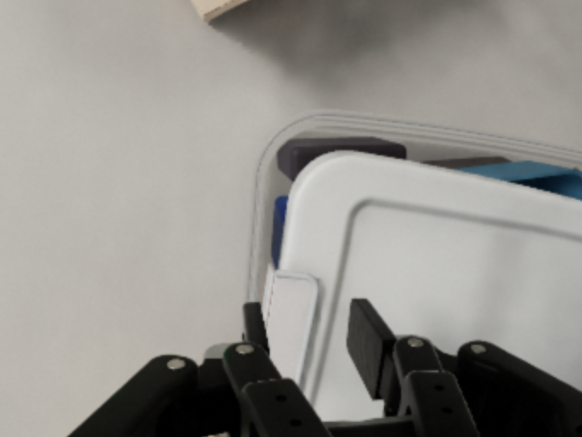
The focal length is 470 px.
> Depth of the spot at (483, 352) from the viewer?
Roughly 122 mm
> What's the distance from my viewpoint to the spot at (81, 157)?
Roughly 272 mm
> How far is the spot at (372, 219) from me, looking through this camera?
Roughly 219 mm
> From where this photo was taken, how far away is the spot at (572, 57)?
Roughly 303 mm
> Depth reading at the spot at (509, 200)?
Roughly 221 mm
